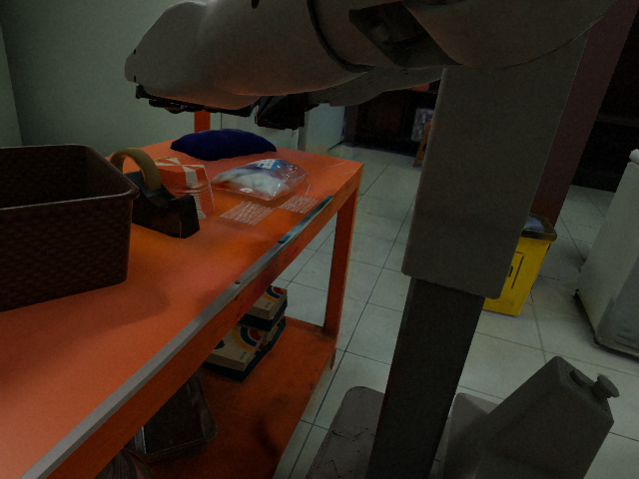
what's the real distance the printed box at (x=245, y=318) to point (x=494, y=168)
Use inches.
Straight line: 41.5 inches.

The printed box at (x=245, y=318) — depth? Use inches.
Roughly 56.9 inches from the viewpoint.

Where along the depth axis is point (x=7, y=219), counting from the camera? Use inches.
18.3 inches or so.

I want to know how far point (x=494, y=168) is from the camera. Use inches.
I'd estimate 23.1 inches.

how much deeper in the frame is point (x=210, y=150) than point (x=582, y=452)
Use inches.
Approximately 17.6 inches.

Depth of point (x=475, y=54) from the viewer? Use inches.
Depth: 9.6 inches.

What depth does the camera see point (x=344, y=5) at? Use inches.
Depth: 10.5 inches.

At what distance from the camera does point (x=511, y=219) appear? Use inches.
Close to 23.7 inches.

